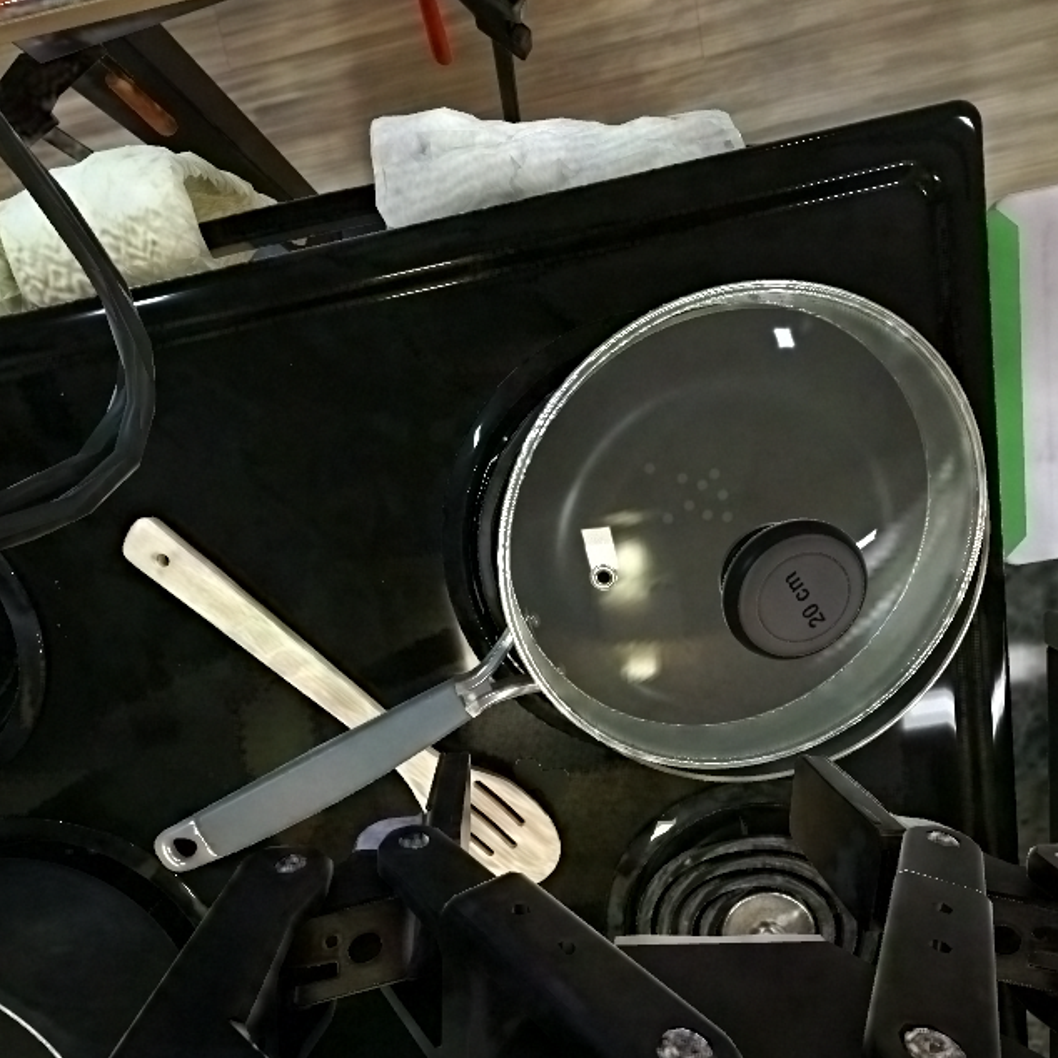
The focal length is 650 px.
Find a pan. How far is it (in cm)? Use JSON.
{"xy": [271, 796], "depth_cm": 27.5}
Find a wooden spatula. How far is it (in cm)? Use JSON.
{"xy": [296, 666], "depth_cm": 35.9}
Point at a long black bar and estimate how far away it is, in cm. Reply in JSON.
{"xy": [256, 229], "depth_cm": 39.3}
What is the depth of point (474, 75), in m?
1.096
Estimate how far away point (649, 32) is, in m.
1.072
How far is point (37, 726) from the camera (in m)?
0.383
